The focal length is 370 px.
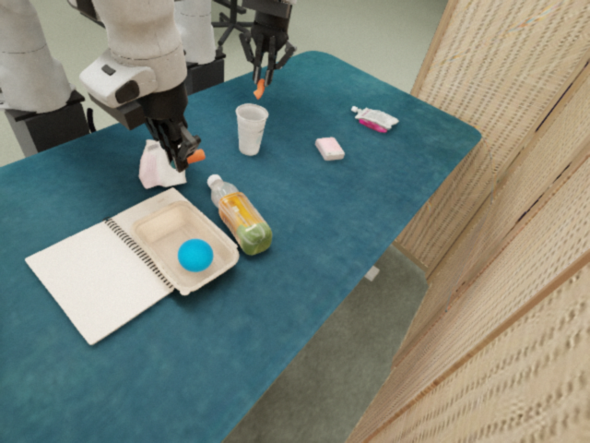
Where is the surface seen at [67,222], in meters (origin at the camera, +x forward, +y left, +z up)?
(0.708, 0.434, -0.003)

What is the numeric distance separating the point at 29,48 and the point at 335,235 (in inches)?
31.29

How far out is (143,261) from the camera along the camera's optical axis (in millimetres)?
667

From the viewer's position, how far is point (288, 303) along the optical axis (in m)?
0.666

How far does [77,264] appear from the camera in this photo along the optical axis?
0.642 metres

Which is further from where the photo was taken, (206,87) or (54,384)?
(206,87)

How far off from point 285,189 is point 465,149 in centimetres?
60.6

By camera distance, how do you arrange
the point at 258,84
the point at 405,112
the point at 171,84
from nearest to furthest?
the point at 171,84
the point at 258,84
the point at 405,112

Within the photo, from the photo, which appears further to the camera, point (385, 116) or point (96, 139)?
point (385, 116)

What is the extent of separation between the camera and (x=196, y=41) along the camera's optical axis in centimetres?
116.6

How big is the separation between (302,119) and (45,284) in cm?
76.1

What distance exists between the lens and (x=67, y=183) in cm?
77.6

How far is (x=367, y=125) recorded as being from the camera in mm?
1112

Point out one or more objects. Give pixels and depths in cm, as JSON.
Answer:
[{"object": "blue ball", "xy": [201, 257], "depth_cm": 63.2}, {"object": "clear bottle", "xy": [255, 241], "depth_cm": 68.3}]

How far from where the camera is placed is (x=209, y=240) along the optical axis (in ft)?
2.316

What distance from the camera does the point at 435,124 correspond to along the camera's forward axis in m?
1.195

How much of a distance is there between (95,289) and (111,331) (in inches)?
3.39

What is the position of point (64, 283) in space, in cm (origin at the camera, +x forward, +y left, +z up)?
(61.4, 38.3, -10.3)
